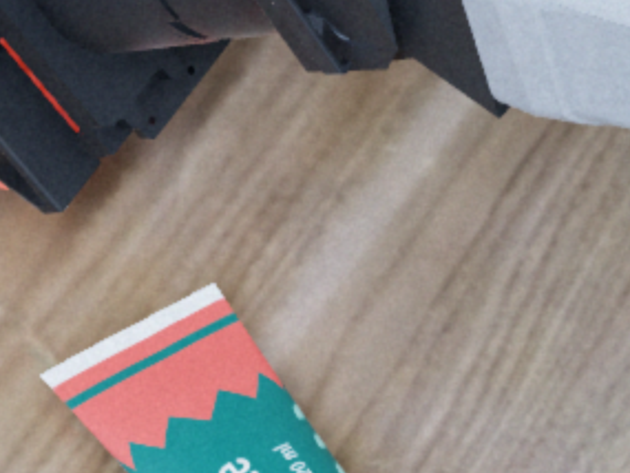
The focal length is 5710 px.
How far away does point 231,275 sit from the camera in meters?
1.681

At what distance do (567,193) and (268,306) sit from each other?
0.321ft

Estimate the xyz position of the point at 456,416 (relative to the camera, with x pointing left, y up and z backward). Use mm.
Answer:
(-41, -52, -1660)

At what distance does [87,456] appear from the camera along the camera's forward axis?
1648 millimetres

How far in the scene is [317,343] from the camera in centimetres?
167.0

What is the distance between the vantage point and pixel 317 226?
1690 mm

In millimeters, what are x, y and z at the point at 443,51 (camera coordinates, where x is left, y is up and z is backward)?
(-32, 47, -1442)

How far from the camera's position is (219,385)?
1647 mm

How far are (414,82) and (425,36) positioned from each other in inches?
10.85

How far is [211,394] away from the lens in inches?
64.74

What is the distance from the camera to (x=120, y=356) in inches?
65.26

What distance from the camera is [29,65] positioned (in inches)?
62.14

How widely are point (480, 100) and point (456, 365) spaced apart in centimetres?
23.3

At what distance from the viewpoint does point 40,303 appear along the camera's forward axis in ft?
5.488

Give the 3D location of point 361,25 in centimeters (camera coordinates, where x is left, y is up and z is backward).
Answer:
(-1.2, 5.3, -144.6)

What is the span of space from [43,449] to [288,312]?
0.085 meters
